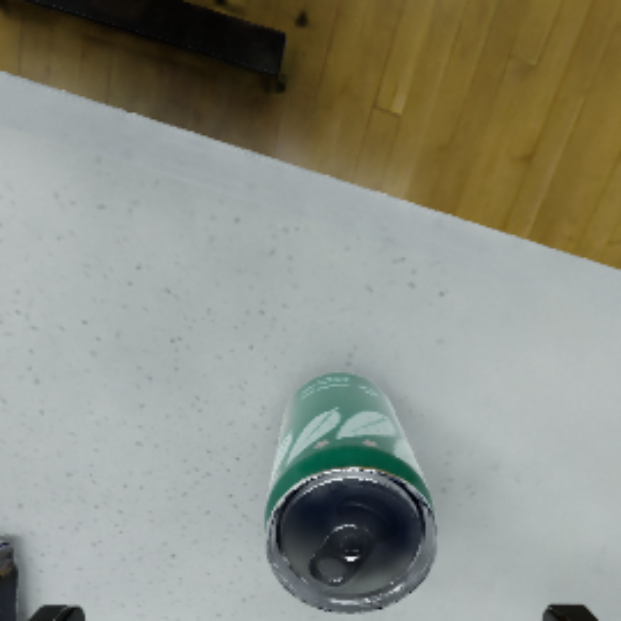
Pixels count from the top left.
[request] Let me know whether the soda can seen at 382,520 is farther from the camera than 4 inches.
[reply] yes
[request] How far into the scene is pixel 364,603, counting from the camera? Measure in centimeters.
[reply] around 13.3 centimeters
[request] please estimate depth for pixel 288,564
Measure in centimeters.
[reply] around 13.6 centimeters
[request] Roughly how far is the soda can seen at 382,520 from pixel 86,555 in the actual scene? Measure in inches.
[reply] around 8.2 inches
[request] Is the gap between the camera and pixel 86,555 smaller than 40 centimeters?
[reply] yes
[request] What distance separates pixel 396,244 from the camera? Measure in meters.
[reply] around 0.221 meters
